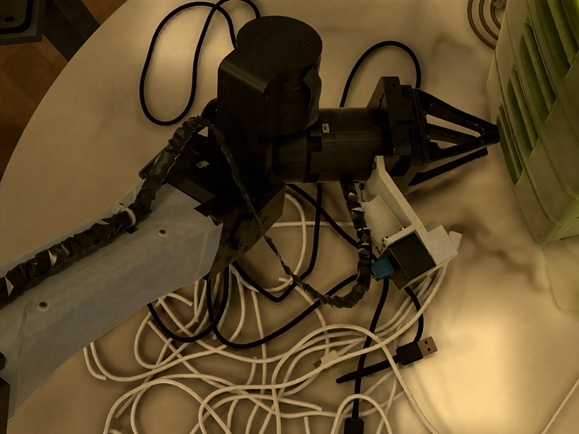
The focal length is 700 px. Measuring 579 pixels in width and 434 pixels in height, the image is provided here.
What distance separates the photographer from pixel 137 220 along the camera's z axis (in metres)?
0.41

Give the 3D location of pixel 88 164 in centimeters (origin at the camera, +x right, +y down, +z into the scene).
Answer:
(-19.2, -5.0, 67.0)

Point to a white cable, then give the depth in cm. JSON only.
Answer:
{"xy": [439, 281], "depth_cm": 57.2}

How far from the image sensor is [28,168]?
67.9 cm

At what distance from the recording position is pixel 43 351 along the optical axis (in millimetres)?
342

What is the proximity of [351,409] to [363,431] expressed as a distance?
2.1 cm

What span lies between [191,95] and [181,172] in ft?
0.73

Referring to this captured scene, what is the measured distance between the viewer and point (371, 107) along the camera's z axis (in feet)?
1.76

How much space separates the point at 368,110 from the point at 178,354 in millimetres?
259

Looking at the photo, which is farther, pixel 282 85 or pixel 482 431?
pixel 482 431

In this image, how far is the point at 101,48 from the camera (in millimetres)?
706

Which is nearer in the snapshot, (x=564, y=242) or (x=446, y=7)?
(x=564, y=242)

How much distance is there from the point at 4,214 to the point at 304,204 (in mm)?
288

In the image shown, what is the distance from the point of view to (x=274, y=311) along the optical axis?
0.60 meters

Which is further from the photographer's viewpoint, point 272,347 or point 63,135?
point 63,135

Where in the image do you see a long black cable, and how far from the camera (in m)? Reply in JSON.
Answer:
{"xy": [214, 8], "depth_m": 0.685}

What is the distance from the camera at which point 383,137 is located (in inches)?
20.28

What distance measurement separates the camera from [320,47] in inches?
18.07

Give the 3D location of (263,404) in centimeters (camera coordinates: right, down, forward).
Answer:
(-2.1, 15.3, 57.0)

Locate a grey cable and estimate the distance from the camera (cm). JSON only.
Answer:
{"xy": [482, 39], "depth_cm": 63.9}
